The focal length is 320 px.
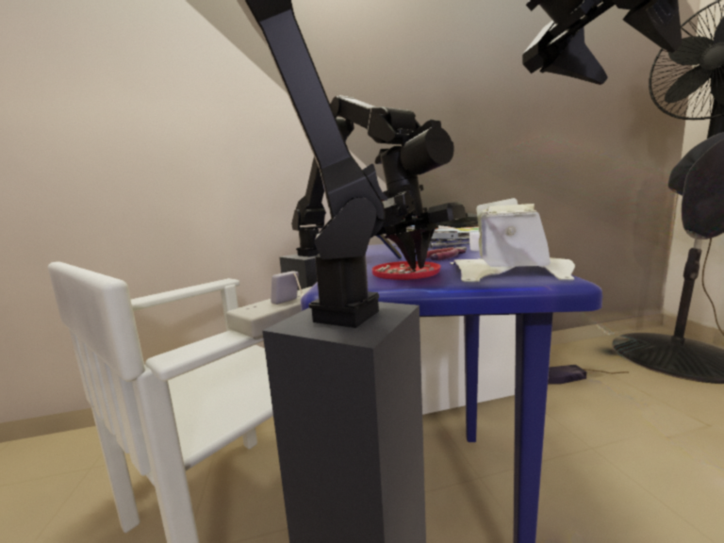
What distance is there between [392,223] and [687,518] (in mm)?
1117

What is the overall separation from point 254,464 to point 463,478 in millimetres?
694

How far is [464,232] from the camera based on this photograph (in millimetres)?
1203

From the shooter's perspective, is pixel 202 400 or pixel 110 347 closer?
pixel 110 347

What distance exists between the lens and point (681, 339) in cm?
157.6

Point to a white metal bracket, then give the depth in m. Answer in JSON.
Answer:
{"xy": [518, 236], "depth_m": 0.533}

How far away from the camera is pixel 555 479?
96.6cm

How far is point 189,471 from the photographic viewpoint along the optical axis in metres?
1.084

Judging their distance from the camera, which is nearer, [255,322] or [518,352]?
[255,322]

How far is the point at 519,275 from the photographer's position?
53.8 cm

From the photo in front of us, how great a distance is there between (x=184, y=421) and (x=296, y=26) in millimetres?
733

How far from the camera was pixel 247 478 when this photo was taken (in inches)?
41.00

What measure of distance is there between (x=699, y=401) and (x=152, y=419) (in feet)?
6.139

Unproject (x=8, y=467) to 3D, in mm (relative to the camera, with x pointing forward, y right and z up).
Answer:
(1159, -1281, -710)

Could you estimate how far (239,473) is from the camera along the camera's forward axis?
1063 millimetres

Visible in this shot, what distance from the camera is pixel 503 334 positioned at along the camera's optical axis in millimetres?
1329

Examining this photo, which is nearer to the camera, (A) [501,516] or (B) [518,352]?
(B) [518,352]

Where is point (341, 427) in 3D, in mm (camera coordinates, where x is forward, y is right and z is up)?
(336, -21, -164)
